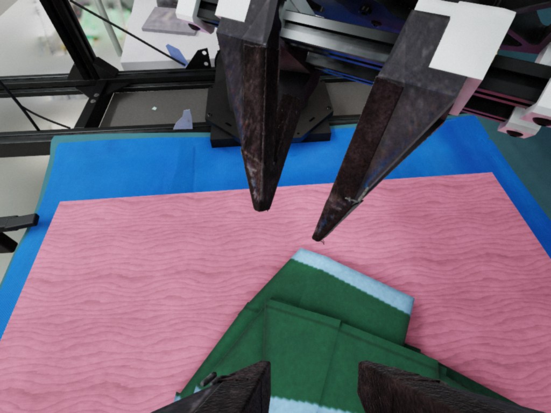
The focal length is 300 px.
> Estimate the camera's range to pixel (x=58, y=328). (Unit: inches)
Around 8.9 in.
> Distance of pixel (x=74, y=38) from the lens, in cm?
52.0 cm.
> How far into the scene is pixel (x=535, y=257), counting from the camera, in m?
It's about 0.257 m away.
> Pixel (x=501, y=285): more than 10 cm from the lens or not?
Yes.
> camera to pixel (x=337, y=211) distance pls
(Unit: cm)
About 12.6 cm from the camera.
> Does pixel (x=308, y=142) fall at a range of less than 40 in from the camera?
Yes.
